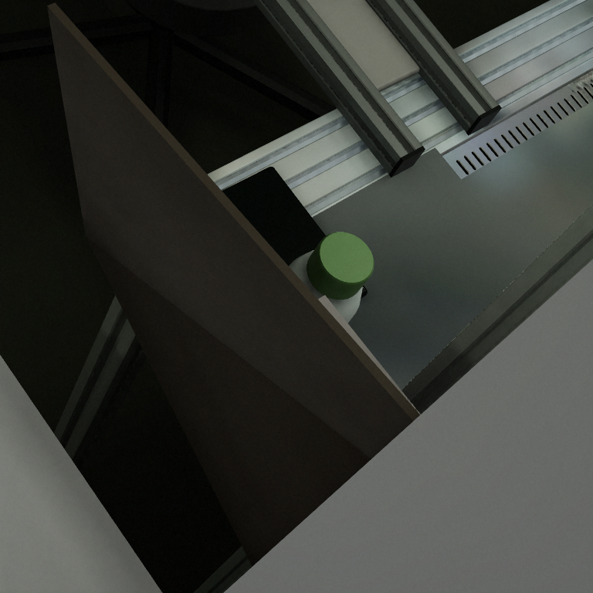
- is the spot at pixel (100, 548) further away than 0.5 m from cam
Answer yes or no.
= yes
- Given the spot at pixel (11, 360) and the spot at pixel (147, 295), return the one closer to the camera.
= spot at pixel (147, 295)
- The leaning board @ (205, 320) is less than 0.5 m from camera, true? Answer yes or no.
= no
- When you look at this picture and think about how far things are from the camera, which would you say is nearer, the spot at pixel (160, 395) or the spot at pixel (440, 198)?
= spot at pixel (440, 198)
- Estimate how far the spot at pixel (100, 548) lies from the leaning board @ (205, 320) in the physical scene. Give it in m.
= 0.203
- Not the pixel distance, the real one: how far is the spot at pixel (11, 360) from the spot at pixel (147, 295)? Give it in m.
= 0.856
- Judging from the image, how far is the spot at pixel (440, 198) from the spot at pixel (225, 390)? Give it in m.
= 0.368
